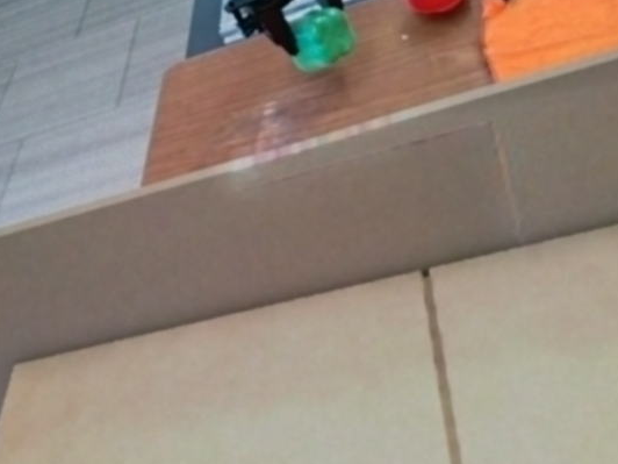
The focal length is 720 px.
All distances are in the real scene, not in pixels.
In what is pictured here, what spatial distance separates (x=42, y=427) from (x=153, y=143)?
0.971ft

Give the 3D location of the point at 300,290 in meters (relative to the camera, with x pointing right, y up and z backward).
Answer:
(-0.005, -0.031, -0.380)

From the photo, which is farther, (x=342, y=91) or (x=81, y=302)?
(x=342, y=91)

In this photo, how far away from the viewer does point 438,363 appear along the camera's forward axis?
0.337 meters

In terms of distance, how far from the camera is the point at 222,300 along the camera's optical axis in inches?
15.13

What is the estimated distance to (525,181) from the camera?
0.316 m

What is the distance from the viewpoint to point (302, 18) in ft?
1.825

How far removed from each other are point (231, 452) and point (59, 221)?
134 millimetres

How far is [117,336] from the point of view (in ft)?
1.347

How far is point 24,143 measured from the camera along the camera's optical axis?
2225 millimetres

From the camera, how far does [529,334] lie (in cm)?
32.6

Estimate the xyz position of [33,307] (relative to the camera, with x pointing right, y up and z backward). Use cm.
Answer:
(-14.6, -4.0, -37.9)

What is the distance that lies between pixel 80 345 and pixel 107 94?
6.395 feet

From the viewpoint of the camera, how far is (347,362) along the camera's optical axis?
1.148 feet

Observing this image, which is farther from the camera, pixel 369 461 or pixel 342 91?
pixel 342 91

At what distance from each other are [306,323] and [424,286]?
64 mm

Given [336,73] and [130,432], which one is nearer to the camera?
[130,432]
